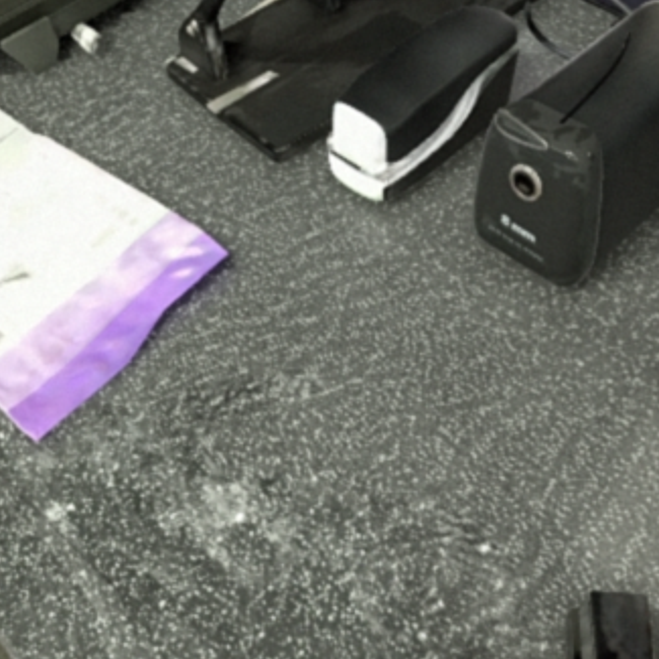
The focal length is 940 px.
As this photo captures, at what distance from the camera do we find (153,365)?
22.63 inches

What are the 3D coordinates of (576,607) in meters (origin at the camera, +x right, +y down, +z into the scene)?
(0.121, 0.136, 0.466)

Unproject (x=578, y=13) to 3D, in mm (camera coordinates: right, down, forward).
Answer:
(196, -249, 739)

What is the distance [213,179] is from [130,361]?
6.26 inches

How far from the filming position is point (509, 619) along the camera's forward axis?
1.528 feet

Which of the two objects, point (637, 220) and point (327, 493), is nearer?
point (327, 493)

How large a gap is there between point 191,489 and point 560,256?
9.88 inches

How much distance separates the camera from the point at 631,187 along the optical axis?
55.8 cm

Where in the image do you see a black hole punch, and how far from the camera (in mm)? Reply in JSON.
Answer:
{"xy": [329, 41], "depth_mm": 723}

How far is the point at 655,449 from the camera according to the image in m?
0.51

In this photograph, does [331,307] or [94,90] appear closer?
[331,307]

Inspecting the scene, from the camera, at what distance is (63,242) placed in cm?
63.7

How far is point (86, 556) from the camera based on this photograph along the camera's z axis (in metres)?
0.51

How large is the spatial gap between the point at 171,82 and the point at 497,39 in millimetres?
259

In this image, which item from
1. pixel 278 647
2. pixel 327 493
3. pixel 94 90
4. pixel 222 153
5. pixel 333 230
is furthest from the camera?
pixel 94 90

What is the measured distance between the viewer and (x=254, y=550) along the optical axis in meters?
0.50

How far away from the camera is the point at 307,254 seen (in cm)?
61.7

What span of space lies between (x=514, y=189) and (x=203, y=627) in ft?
0.97

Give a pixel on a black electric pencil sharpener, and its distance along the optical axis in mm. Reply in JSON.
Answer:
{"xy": [629, 88], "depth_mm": 535}
